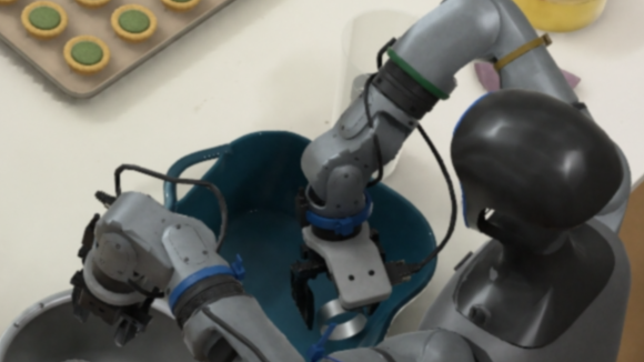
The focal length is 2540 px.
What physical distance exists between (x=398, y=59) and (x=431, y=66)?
3.2 centimetres

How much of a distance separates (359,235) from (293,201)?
17.7 cm

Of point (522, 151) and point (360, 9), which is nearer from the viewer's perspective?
point (522, 151)

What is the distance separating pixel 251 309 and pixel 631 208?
1.758 metres

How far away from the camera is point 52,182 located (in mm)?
2575

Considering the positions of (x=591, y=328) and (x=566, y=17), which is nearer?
(x=591, y=328)

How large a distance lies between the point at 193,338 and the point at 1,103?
2.136ft

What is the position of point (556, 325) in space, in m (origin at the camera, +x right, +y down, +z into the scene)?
(0.202, 0.125, 2.195)

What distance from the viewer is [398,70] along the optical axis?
2348 mm

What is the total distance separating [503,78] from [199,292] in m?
0.421

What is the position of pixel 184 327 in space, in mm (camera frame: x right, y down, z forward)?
(-111, 118, 2064)

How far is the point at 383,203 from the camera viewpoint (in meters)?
2.532

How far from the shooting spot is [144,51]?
270.3 centimetres

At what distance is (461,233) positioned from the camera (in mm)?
2617

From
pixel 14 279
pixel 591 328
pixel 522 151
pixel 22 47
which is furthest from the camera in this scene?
pixel 22 47

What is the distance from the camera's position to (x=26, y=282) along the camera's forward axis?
249.2cm

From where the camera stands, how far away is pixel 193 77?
106.06 inches

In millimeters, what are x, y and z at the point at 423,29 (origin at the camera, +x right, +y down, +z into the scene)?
(94, -140, 2343)

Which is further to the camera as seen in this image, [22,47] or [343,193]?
[22,47]

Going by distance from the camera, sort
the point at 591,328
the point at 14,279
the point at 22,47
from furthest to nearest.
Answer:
the point at 22,47 > the point at 14,279 > the point at 591,328

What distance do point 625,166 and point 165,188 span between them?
45.8 centimetres

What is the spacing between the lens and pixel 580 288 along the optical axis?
2.210 m

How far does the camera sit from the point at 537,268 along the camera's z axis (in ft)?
7.158
